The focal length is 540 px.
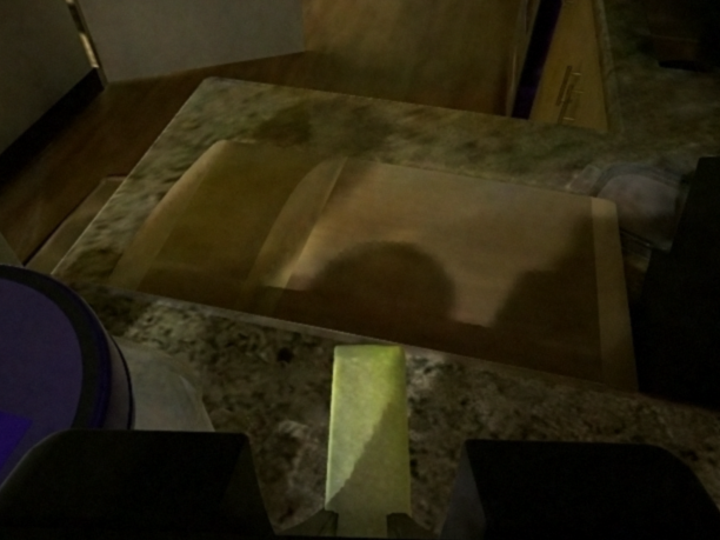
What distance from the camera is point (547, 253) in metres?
0.55

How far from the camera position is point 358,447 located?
14.1cm

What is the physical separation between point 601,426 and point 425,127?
48.4cm

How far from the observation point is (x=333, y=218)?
1.894ft

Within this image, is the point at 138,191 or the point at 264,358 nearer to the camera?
the point at 264,358

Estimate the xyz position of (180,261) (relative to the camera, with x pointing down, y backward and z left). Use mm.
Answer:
(-8, -534, 177)

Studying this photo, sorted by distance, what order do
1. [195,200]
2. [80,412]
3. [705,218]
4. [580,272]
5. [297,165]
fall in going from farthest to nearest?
[297,165], [195,200], [580,272], [705,218], [80,412]

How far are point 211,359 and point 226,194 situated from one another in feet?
0.94

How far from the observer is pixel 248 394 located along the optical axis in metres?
0.34

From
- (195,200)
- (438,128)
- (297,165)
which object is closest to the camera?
(195,200)

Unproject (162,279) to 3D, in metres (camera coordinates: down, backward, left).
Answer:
(0.009, -0.519, 0.189)

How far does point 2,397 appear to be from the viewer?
5.75 inches

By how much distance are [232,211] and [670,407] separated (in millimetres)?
436

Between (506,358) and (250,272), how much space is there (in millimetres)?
251

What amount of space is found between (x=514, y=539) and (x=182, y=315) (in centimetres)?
36.1

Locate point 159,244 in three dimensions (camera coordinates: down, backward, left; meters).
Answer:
(-0.026, -0.548, 0.203)

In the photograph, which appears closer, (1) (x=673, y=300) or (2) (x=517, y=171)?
(1) (x=673, y=300)

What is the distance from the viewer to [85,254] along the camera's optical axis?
0.56m

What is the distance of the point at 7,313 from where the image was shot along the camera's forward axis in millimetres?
164

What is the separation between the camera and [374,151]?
682 millimetres

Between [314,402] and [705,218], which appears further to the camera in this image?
[705,218]

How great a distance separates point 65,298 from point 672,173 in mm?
674

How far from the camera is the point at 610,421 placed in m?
0.33
